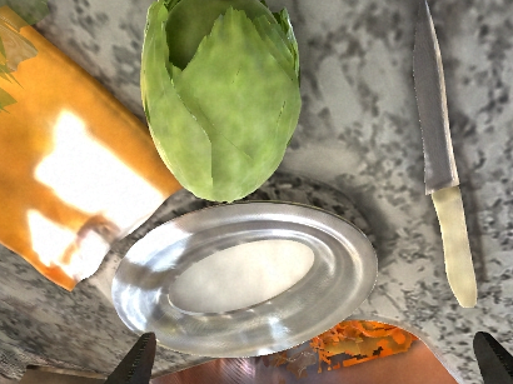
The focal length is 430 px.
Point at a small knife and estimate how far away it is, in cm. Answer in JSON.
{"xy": [431, 68], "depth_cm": 19.6}
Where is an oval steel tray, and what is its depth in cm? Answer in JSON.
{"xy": [243, 305], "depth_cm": 33.7}
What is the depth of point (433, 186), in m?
0.234
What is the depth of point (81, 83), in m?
0.228
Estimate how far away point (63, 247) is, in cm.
31.7
